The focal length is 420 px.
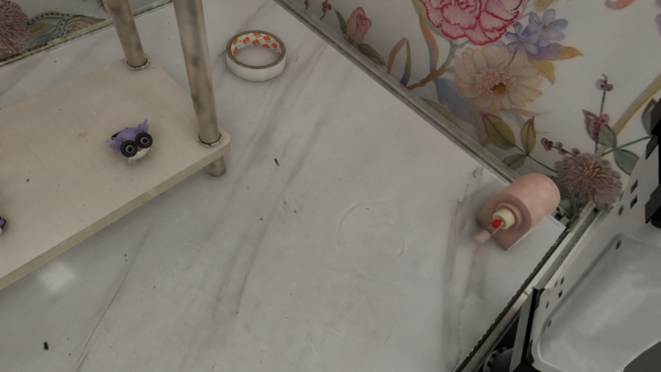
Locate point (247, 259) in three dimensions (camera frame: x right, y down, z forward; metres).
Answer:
(-0.097, 0.086, 0.489)

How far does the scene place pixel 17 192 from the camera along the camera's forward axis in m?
0.427

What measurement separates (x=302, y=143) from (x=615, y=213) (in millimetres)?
426

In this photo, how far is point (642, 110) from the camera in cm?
49.8

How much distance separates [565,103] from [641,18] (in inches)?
5.19

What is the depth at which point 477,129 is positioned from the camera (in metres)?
0.691

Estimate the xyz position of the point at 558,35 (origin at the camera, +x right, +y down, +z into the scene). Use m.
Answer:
(0.283, -0.188, 0.522)

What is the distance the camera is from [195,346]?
431 mm

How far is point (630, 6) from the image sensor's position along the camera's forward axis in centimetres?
45.3

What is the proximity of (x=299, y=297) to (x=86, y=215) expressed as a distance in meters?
0.237

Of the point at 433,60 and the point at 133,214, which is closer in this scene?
the point at 133,214

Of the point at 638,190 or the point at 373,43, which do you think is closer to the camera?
the point at 638,190

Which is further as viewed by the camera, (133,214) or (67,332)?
(133,214)

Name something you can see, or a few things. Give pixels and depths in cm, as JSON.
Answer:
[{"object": "round white roll", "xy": [254, 37], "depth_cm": 67.8}]

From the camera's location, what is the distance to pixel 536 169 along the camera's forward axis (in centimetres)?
65.2

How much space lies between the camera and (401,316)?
0.477 meters

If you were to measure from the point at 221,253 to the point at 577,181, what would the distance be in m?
0.509

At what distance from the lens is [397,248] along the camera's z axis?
20.62 inches
